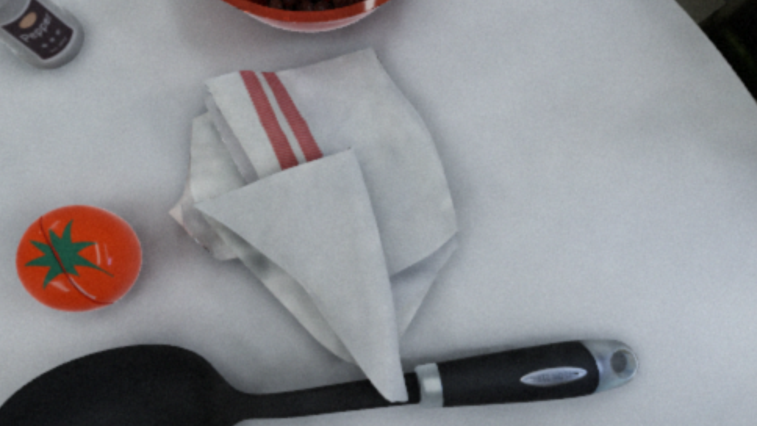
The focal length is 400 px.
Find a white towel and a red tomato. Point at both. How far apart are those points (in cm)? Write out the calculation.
White towel: pixel (357, 191), depth ≈ 18.8 cm
Red tomato: pixel (66, 245), depth ≈ 20.8 cm
Difference across the image ≈ 15.2 cm
Depth difference = 20.8 − 18.8 = 2.0 cm
Distance = √(difference across the image² + depth difference²) = √(15.2² + 2.0²) = 15.3 cm
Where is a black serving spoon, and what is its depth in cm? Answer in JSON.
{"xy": [185, 412], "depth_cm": 23.0}
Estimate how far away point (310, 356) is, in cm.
23.9
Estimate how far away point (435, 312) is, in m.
0.243
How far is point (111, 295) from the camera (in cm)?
21.8
